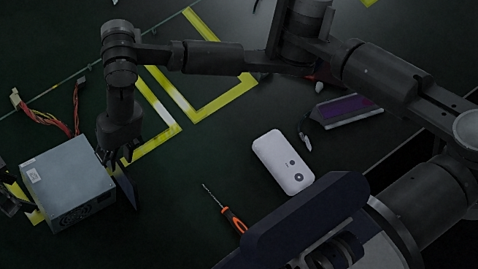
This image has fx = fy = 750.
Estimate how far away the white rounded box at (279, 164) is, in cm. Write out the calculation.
True size: about 7.6 cm
Opposite edges: (270, 172), (296, 152)
Size in pixels = sqrt((296 - 270)^2 + (172 - 152)^2) = 33 px
Depth = focal length * true size / size in pixels = 750 * 7.6 / 33 = 172.7 cm
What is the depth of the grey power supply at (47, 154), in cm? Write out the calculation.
True size: about 15.4 cm
Opposite edges: (20, 171), (83, 133)
Size in pixels = sqrt((83 - 20)^2 + (171 - 133)^2) = 74 px
Depth = focal length * true size / size in pixels = 750 * 15.4 / 74 = 156.1 cm
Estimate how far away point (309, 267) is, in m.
0.806
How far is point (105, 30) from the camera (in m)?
1.251
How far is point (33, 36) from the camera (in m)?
1.773
